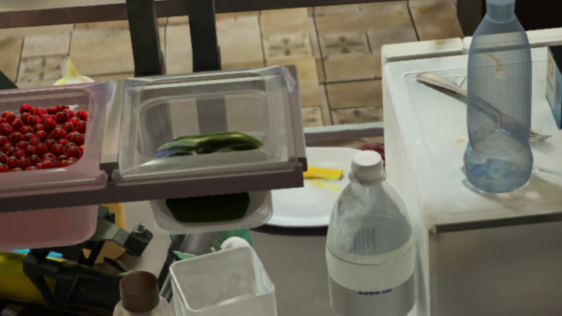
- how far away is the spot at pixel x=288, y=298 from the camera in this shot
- 1.84 metres
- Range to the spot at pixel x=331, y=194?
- 2.03 metres
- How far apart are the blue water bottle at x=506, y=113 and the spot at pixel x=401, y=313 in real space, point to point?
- 0.27 metres
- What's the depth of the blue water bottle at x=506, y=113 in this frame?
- 1.42 metres
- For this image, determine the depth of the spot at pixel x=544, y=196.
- 1.47 metres
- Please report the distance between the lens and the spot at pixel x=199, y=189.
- 1.35 metres
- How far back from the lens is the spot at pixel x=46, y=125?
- 1.45 metres
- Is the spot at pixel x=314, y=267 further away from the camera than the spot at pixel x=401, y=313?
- Yes
